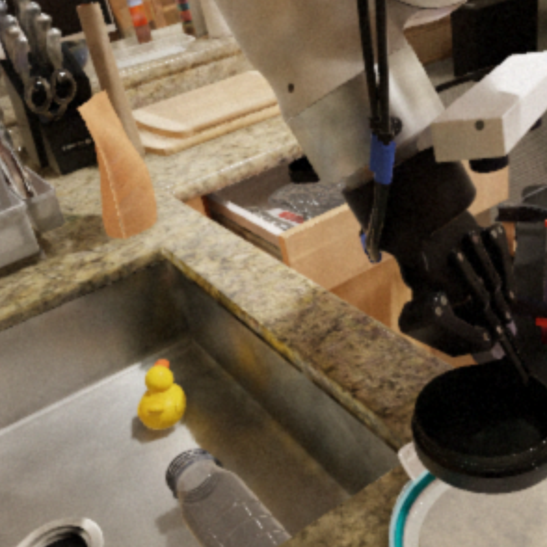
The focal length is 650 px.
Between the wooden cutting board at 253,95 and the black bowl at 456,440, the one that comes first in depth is the black bowl.
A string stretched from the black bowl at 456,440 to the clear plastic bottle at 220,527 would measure 25.8 cm.
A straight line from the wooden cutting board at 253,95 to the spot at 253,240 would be 42.5 cm long.
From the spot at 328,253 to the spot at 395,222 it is 60.7 cm.
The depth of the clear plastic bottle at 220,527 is 57.8 cm.
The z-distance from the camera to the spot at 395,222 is 38.8 cm.
